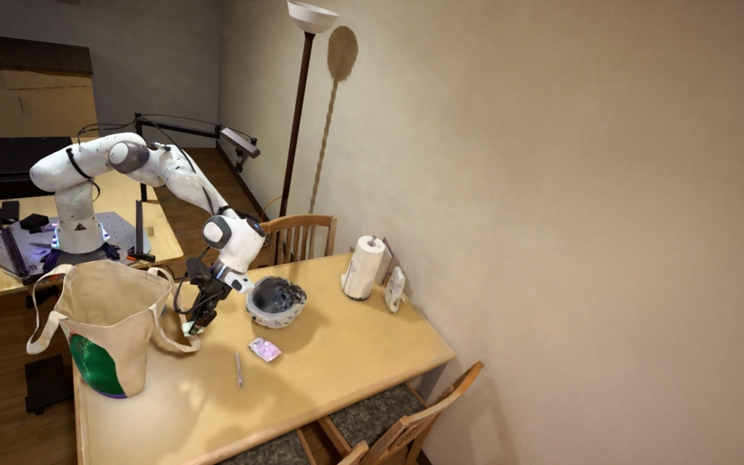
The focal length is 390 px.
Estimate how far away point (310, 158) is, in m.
2.60
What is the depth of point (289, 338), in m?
1.54
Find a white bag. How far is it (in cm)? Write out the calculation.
Position in the image: (393, 289)
Edges: (393, 269), (393, 313)
Span in the image = 313 - 269 = 44 px
Real span ≈ 20.3 cm
Depth = focal length · real span / span in the image = 390 · 20.3 / 44 = 179.9 cm
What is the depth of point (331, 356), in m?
1.52
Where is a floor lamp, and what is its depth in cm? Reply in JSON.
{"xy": [303, 17], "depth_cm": 184.9}
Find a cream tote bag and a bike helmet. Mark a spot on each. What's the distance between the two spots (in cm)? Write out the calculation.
Cream tote bag: pixel (108, 306), depth ≈ 127.3 cm
Bike helmet: pixel (282, 303), depth ≈ 163.7 cm
Offset in the image plane ≈ 48.1 cm
Depth offset = 163.7 - 127.3 = 36.4 cm
Straight-line distance = √(offset in the image plane² + depth offset²) = √(48.1² + 36.4²) = 60.3 cm
